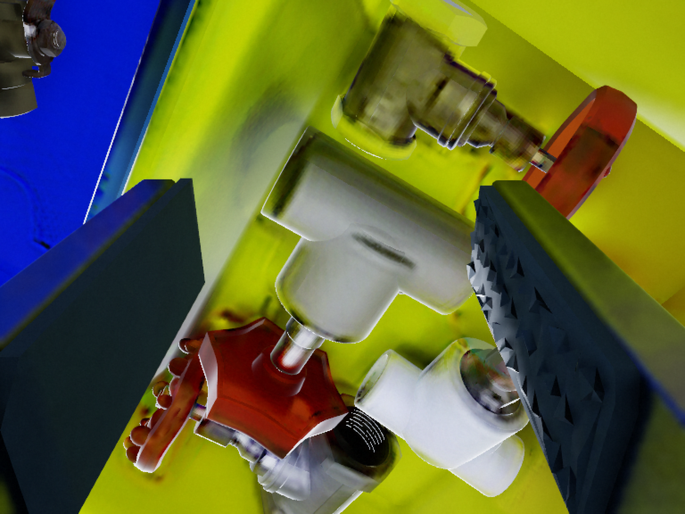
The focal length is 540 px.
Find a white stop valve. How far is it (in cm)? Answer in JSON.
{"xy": [480, 427], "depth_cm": 18.3}
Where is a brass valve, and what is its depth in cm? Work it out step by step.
Position in the image: (422, 78)
Edge pixels: (367, 51), (601, 179)
Apparent size = sqrt((601 - 367)^2 + (179 - 51)^2) = 267 px
Physical size ≈ 7.0 cm
Distance = focal length * physical size / apparent size = 540 * 7.0 / 267 = 14.2 cm
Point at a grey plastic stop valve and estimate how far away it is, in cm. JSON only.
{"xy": [343, 293], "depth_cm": 16.9}
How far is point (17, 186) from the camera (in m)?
0.230
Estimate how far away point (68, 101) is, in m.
0.204
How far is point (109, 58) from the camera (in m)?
0.192
